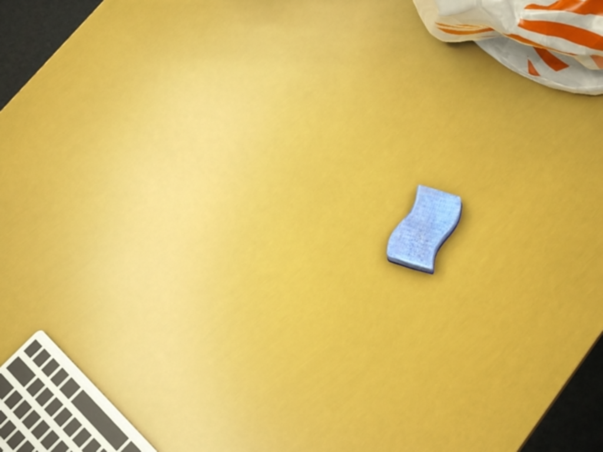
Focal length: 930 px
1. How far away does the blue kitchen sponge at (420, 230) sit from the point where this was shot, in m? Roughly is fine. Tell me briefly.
Close to 1.2 metres.
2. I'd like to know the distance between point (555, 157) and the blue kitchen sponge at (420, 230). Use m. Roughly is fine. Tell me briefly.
0.2 metres
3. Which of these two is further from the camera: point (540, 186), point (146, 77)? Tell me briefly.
Looks like point (146, 77).
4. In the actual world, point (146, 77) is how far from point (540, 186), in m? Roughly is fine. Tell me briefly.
~0.6 metres
